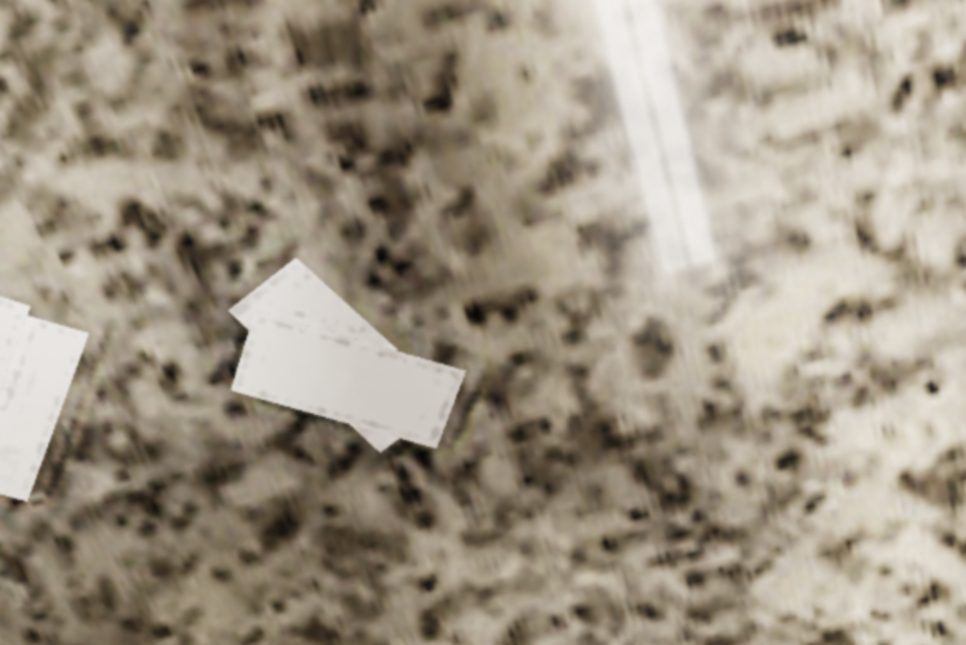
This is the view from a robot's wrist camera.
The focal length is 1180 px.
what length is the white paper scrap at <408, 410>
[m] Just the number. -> 0.026
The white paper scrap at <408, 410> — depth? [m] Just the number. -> 0.143
